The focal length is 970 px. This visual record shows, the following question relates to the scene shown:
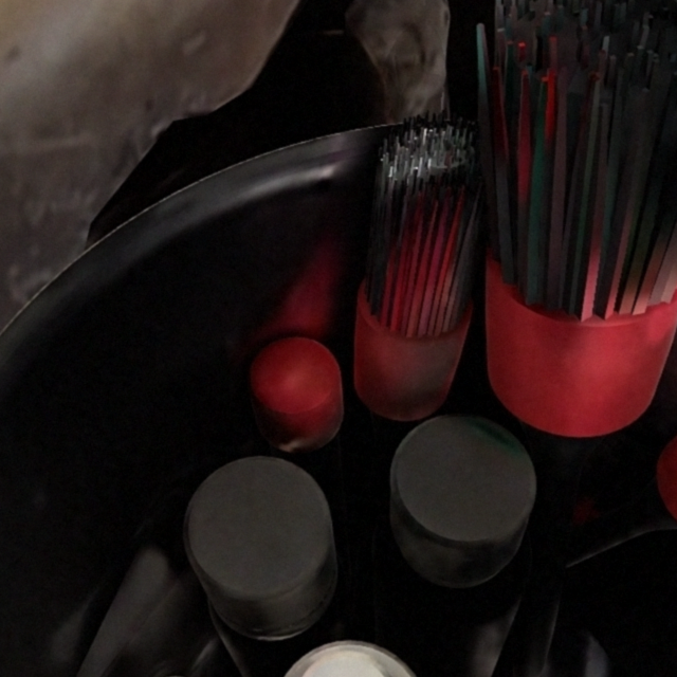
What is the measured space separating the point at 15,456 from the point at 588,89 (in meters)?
0.104

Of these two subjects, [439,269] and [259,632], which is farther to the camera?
[259,632]

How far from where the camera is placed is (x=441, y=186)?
0.153 meters

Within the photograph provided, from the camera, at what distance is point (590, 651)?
0.296m

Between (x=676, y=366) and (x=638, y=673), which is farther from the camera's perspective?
(x=638, y=673)

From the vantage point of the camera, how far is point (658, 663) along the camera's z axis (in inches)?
10.45

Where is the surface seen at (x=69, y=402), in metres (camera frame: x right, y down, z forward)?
(-0.046, 0.011, 0.165)

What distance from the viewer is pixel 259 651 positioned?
19.8cm

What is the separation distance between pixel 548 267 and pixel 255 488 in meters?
0.069

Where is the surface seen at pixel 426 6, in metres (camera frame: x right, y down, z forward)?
(0.031, -0.117, 0.337)

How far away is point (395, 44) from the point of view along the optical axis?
0.331m

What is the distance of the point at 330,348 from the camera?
213 mm

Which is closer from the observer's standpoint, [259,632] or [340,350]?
[259,632]

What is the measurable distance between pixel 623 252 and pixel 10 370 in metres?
0.093

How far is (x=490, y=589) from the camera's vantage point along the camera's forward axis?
7.75 inches

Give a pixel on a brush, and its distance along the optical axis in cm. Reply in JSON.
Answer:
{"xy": [628, 62], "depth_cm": 11.5}

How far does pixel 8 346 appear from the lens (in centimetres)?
14.8

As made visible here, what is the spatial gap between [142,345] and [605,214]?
0.084m
